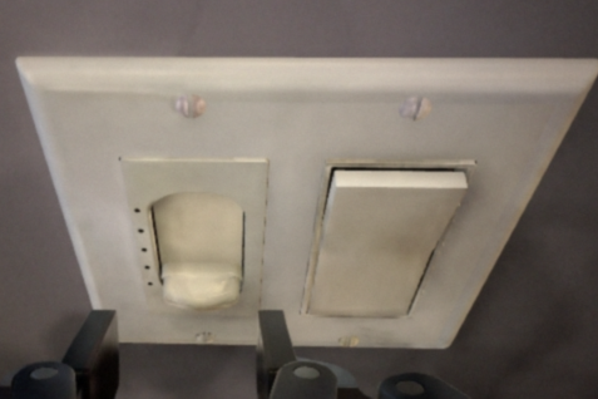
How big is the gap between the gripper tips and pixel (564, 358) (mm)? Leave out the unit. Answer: 136
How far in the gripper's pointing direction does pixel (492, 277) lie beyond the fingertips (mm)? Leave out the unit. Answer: 12
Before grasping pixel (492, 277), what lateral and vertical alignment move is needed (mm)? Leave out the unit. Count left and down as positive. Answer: -87, -15
